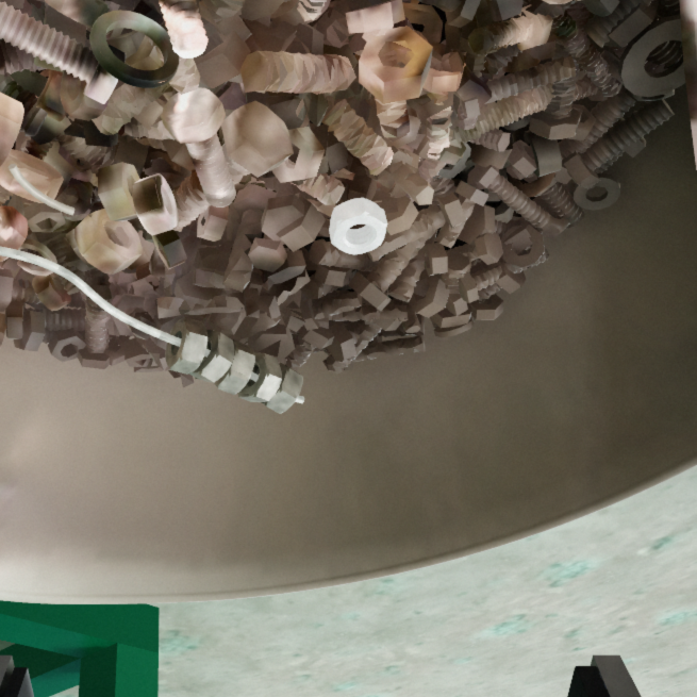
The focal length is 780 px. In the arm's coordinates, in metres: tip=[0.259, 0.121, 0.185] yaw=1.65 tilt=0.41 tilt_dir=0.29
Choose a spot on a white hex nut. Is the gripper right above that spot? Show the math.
White hex nut: pixel (359, 205)
Where the gripper would land: (247, 132)
Offset right in the image ~ 0.026 m
Offset up in the image ~ 0.000 m
Image right, in the arm's axes = (cos(yaw), sin(yaw)) = (cos(1.65), sin(1.65)) = (-0.079, 0.997)
Image up, in the arm's axes = (-sin(yaw), cos(yaw)) = (-0.997, -0.079)
Move = offset right * image right + offset up * image up = 0.026 * (-0.079, 0.997) + 0.000 * (-0.997, -0.079) = (-0.002, 0.026) m
Target = tip + move = (0.259, 0.121) + (-0.002, 0.026) = (0.257, 0.147) m
Distance to move = sqrt((-0.002)**2 + 0.026**2) = 0.026 m
Lined up (within 0.02 m)? 0.026 >= 0.02, so no
